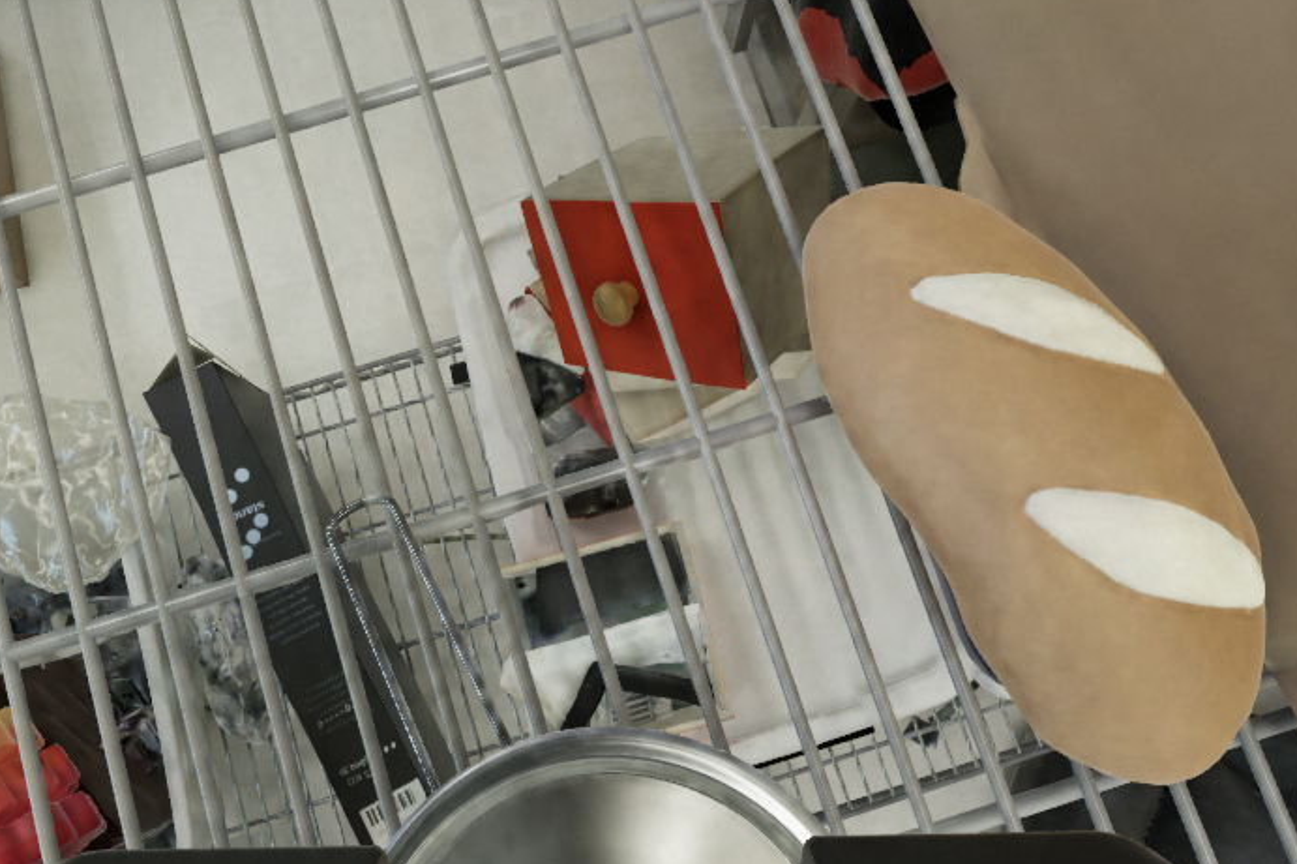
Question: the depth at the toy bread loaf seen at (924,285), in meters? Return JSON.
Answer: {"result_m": 0.173}

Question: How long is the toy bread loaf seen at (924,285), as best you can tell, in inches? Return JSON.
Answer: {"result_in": 5.3}

